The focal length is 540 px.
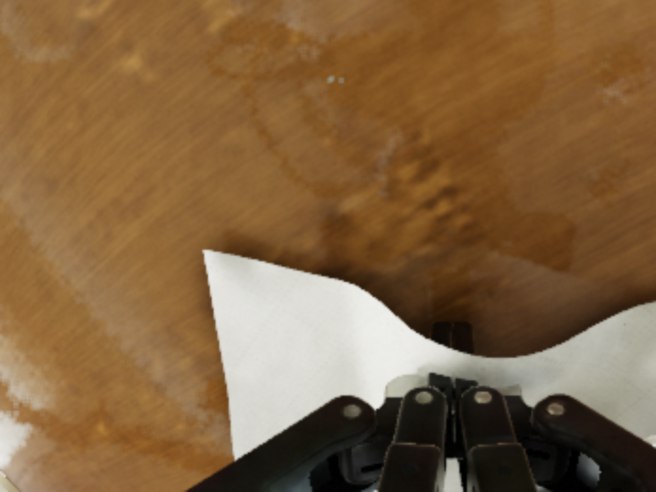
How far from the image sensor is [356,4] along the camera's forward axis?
0.145 meters

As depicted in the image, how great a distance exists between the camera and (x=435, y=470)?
106mm

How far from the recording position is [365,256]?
0.175 meters

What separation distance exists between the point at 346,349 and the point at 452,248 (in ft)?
0.171

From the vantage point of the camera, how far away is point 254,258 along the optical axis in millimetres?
183

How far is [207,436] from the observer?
0.223 meters

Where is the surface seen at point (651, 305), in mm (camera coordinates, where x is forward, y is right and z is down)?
(155, 106, 20)

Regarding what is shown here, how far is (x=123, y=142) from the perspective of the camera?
176 millimetres

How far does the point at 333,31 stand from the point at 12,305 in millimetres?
182

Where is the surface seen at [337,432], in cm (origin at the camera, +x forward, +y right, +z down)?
(12.6, 0.1, 4.5)

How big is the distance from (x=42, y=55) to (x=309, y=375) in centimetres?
15.2

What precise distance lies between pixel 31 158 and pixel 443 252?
15.7cm

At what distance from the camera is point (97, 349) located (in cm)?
21.5

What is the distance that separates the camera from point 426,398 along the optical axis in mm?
133

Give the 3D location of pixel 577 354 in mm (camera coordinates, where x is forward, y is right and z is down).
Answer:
(151, 76, 34)

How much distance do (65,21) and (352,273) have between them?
5.27 inches

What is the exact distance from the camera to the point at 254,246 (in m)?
0.181

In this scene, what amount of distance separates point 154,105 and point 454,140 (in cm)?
9.7
